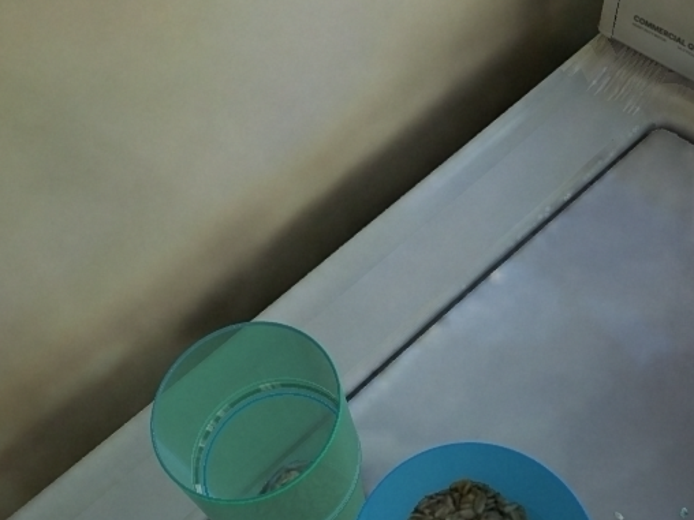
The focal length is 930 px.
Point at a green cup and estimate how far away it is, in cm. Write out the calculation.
Location: (253, 406)
Edge pixels: (205, 513), (341, 385)
Span in the image = √((341 − 205)² + (513 − 385)²) = 187 px
True span ≈ 8.9 cm
Distance = focal length × true span ÷ span in the image = 930 × 8.9 ÷ 187 = 44.3 cm
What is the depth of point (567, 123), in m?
0.659
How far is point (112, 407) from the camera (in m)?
0.660
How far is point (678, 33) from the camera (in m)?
0.641
